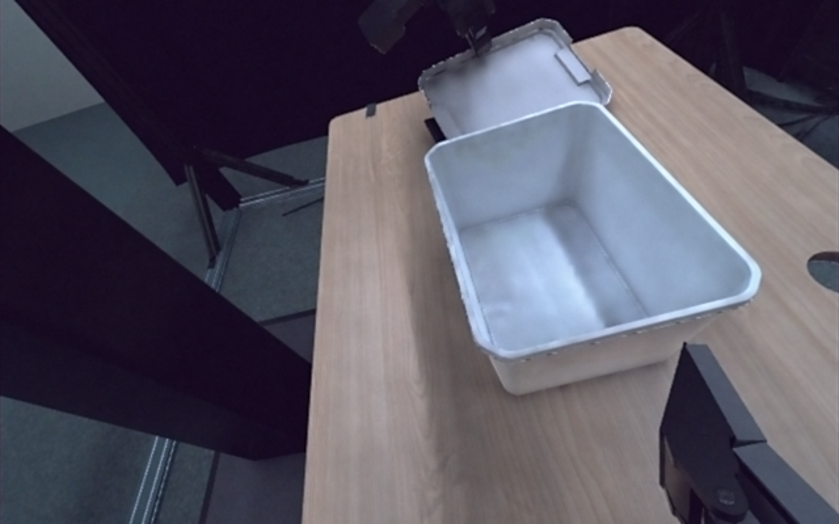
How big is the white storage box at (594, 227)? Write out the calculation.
Physical size ~ 25.3 cm
Edge pixels: (559, 104), (635, 367)
Apparent size = sqrt((635 - 559)**2 + (367 - 104)**2) = 274 px
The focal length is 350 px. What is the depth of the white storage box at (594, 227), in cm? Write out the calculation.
Depth = focal length * physical size / apparent size = 350 * 25.3 / 274 = 32.3 cm
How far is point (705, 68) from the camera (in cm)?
135.1
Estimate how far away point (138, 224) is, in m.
1.81
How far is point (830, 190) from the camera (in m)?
0.37
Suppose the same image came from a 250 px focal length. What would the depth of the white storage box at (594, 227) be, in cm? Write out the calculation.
Depth = focal length * physical size / apparent size = 250 * 25.3 / 274 = 23.1 cm
